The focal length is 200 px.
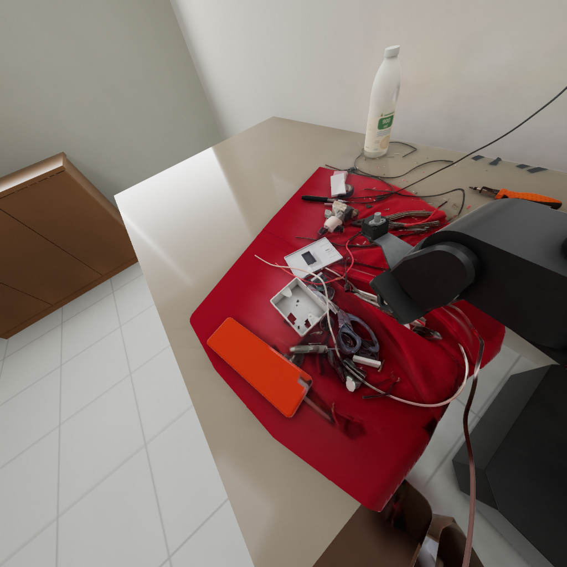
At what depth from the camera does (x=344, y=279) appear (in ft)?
1.496

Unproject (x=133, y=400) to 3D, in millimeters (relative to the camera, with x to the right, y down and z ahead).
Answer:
(-908, 710, 1195)

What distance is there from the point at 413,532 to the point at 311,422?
1.467 ft

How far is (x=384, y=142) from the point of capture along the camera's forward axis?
732 mm

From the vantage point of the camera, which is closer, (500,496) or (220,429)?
(220,429)

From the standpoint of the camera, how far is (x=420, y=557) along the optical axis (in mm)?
691

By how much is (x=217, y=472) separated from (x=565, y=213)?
132.7cm

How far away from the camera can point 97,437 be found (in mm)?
1114

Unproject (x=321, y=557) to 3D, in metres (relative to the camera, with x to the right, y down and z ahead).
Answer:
(0.090, 0.644, 0.463)

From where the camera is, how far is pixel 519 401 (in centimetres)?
72.7

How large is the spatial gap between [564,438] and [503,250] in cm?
103.8

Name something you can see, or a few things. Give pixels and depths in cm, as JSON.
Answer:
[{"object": "white bottle", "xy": [382, 88], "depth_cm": 61.7}, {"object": "wire", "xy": [469, 403], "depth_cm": 28.0}, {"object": "scissors", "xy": [348, 327], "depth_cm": 39.4}, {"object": "orange case", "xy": [270, 367], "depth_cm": 37.1}, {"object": "white box", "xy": [292, 296], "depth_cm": 44.8}]

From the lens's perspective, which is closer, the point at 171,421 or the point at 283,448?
the point at 283,448

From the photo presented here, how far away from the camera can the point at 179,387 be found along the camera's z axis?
1186 mm

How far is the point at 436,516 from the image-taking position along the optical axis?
0.551 m

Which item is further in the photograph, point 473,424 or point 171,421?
point 171,421

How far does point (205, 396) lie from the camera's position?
1.279 feet

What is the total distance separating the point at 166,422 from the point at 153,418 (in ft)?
0.305
